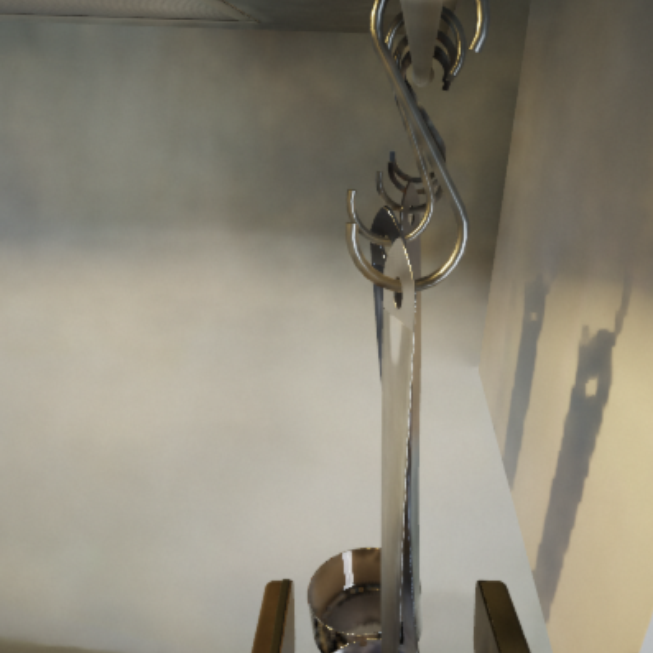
i need the depth for the surface at (242, 254)
In centimetres, please.
about 46.8 cm

Quick one: depth of the silver ladle at (398, 382)? In centimetres, please.
about 15.2 cm

what is distance of the surface at (282, 611) to the camera
In centimetres, please.
about 11.7 cm

the surface at (604, 298) vs the surface at (393, 324), which is further away
the surface at (604, 298)

